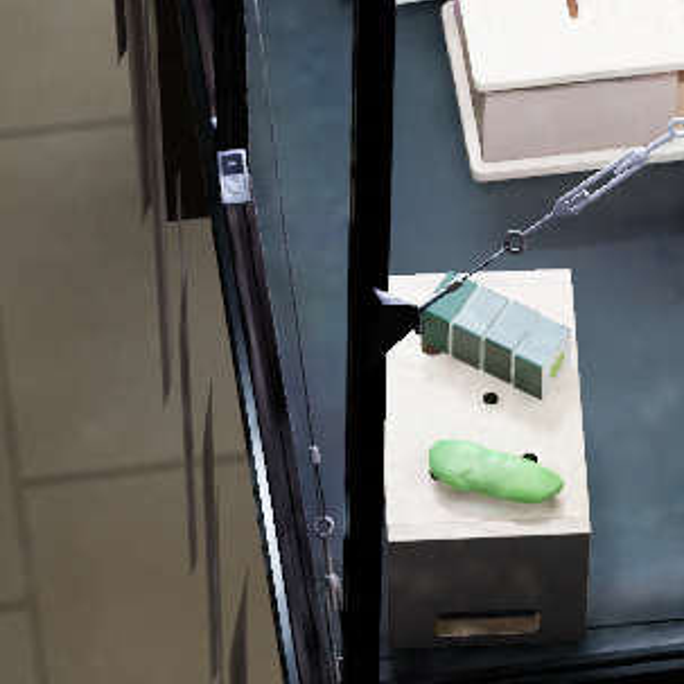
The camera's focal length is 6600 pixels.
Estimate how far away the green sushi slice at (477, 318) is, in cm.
431.2
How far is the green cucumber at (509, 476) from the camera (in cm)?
415.6
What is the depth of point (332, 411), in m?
4.322
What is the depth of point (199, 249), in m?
5.337
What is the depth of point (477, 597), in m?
4.171
